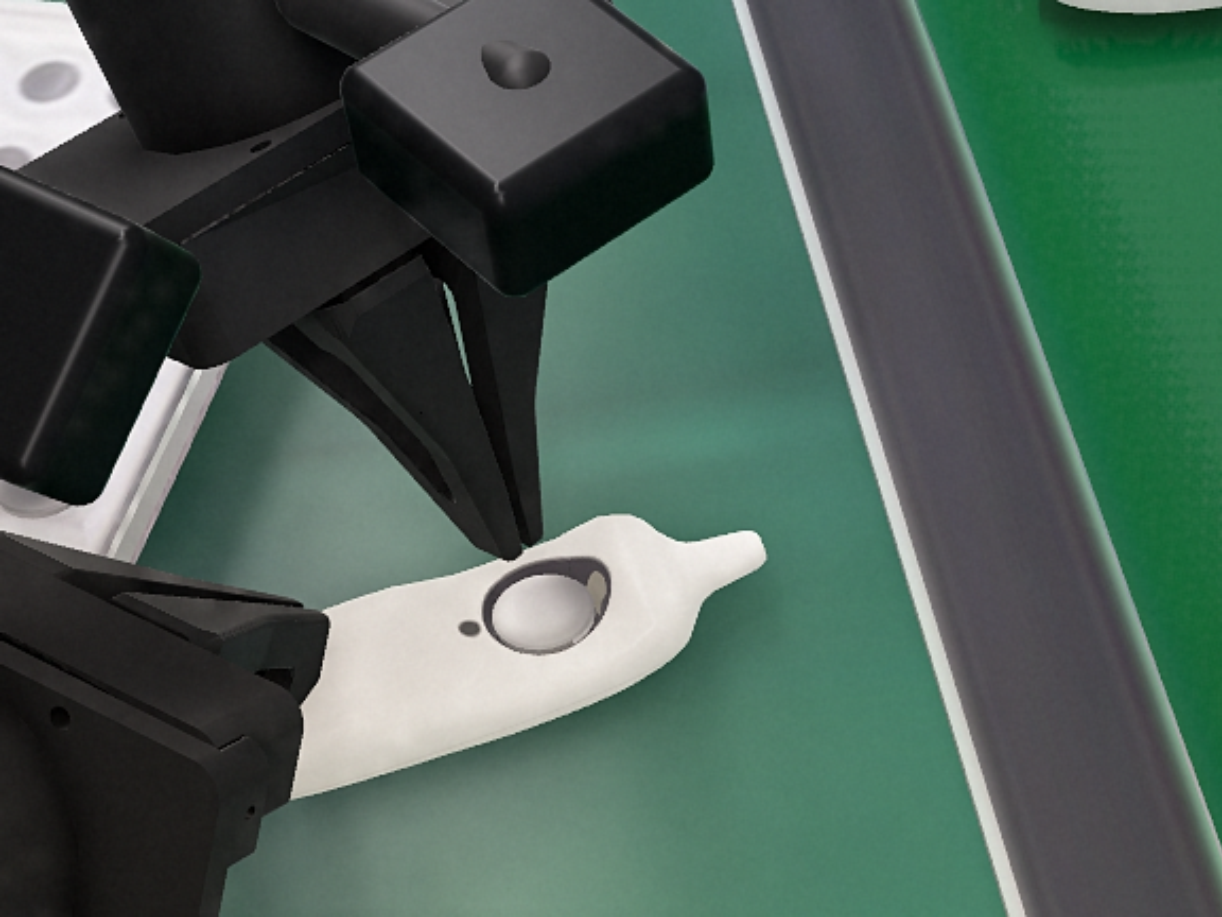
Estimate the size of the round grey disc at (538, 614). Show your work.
True size ≈ 2.0 cm
Opposite edges: (492, 614), (593, 614)
Size in the image = 593 - 492 = 101 px
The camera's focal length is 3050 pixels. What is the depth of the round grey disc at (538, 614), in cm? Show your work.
Depth = focal length × true size / size in the image = 3050 × 2.0 / 101 = 60.4 cm
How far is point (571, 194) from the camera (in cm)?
45.0
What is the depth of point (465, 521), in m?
0.575
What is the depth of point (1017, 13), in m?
0.733
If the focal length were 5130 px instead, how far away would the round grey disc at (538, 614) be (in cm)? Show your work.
Depth = focal length × true size / size in the image = 5130 × 2.0 / 101 = 101.6 cm
